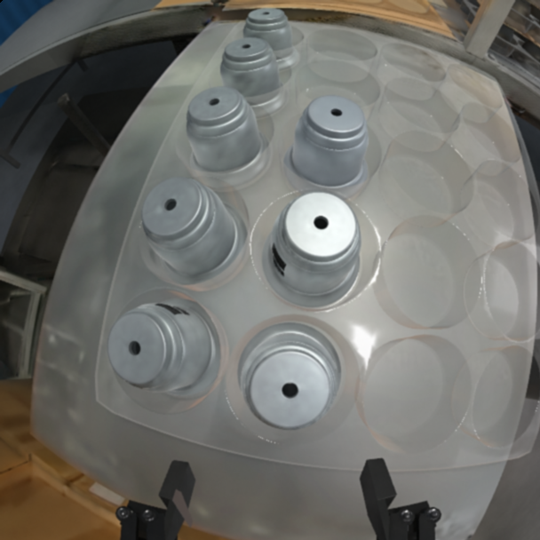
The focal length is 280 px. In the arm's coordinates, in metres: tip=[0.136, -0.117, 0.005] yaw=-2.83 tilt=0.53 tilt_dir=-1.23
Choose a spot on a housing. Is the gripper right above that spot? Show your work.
Housing: at (315, 261)
Spot straight below the gripper: (280, 428)
Gap right in the picture ≈ 0.023 m
Gap up in the picture ≈ 0.107 m
Picture right, in the arm's axes = (cos(yaw), sin(yaw)) = (cos(-2.83), sin(-2.83)) = (-0.952, -0.307)
Picture up, in the arm's axes = (-sin(yaw), cos(yaw)) = (0.307, -0.952)
Move = gap right · picture right + gap up · picture up = 0.023 · (-0.952, -0.307) + 0.107 · (0.307, -0.952) = (0.011, -0.109) m
Goal = tip + move = (0.136, -0.117) + (0.011, -0.109) = (0.147, -0.226) m
Distance to move = √(0.011² + (-0.109)²) = 0.110 m
Lined up (within 0.02 m)? 0.110 ≥ 0.02, so no
